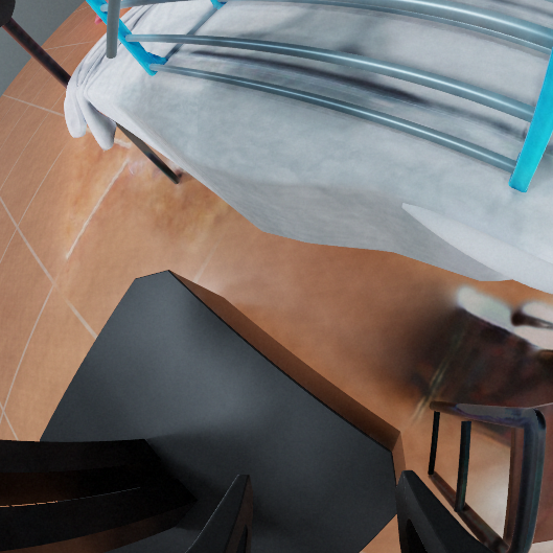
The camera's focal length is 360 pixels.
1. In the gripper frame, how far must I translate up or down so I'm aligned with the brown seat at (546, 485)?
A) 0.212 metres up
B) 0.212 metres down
B
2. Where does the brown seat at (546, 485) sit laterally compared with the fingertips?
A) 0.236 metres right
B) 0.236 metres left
A
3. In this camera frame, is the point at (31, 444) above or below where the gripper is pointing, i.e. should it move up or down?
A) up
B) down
B
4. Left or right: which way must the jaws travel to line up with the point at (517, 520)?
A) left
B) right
B
